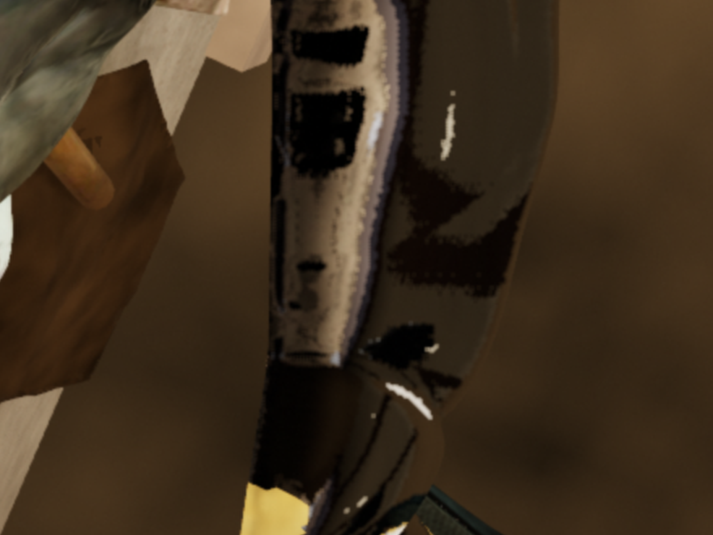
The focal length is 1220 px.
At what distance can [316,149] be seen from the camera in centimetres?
13.5

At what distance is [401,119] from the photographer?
0.138m

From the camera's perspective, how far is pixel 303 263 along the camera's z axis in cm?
14.1

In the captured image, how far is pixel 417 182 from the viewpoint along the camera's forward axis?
0.471ft

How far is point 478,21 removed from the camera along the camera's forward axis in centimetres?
14.1

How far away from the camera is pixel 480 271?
6.54 inches

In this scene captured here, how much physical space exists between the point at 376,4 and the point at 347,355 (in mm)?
43

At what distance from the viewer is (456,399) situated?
0.187 m

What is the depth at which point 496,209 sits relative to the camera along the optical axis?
164 mm

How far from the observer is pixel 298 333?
14.5 centimetres

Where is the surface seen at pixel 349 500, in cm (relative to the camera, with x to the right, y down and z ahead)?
(-0.1, 2.7, 14.1)

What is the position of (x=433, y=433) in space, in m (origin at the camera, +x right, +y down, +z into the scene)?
(0.011, 0.023, 0.173)

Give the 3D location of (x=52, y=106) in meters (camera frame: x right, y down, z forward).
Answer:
(-0.061, -0.032, 0.243)
